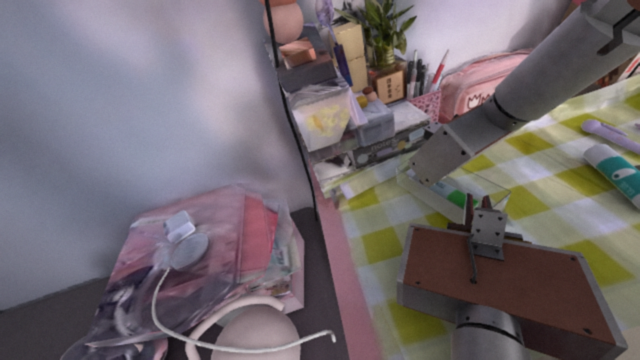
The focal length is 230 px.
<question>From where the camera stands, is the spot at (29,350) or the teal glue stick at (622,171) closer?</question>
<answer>the teal glue stick at (622,171)</answer>
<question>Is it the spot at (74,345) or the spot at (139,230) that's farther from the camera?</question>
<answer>the spot at (139,230)</answer>
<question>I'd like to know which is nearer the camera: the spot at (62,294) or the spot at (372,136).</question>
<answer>the spot at (372,136)</answer>
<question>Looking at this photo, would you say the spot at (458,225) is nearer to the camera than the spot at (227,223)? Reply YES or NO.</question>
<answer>YES</answer>
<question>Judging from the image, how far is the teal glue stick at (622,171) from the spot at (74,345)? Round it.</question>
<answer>88 centimetres</answer>
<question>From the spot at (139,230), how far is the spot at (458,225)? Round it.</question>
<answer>63 centimetres</answer>
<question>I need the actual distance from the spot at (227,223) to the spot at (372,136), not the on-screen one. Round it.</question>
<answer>33 centimetres</answer>
